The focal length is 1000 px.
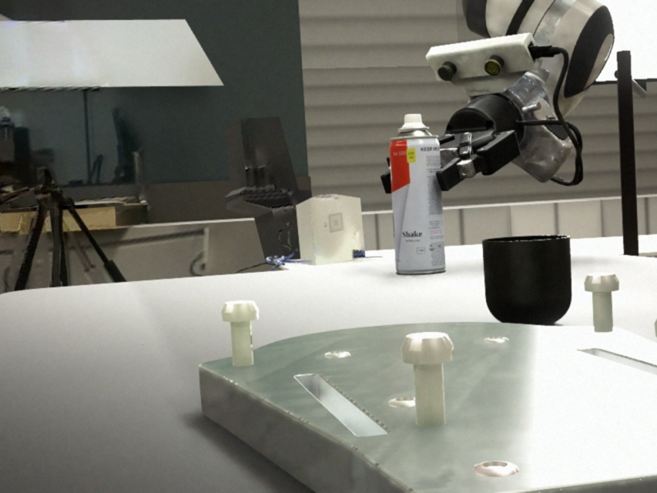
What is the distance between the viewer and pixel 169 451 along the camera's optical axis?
0.352 m

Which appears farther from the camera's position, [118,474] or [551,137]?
[551,137]

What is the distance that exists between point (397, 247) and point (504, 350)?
0.637 m

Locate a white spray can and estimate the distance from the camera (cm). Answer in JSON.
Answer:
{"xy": [416, 256], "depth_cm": 102.0}

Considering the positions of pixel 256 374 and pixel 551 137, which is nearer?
pixel 256 374

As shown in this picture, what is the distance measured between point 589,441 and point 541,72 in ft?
3.129

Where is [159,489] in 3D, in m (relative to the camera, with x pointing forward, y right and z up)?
(0.305, -0.052, -0.074)

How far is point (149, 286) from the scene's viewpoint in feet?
3.504

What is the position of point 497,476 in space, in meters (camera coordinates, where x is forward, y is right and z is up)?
(0.227, 0.038, -0.052)

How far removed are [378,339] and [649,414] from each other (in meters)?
0.183

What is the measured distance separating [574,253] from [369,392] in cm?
92.9

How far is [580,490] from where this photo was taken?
0.219m

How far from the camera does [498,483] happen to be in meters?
0.222

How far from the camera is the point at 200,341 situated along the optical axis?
2.051 ft

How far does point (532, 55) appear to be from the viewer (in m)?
1.068

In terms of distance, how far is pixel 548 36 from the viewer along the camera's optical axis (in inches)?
44.06

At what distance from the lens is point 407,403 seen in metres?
0.306

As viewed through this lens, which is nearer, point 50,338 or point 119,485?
point 119,485
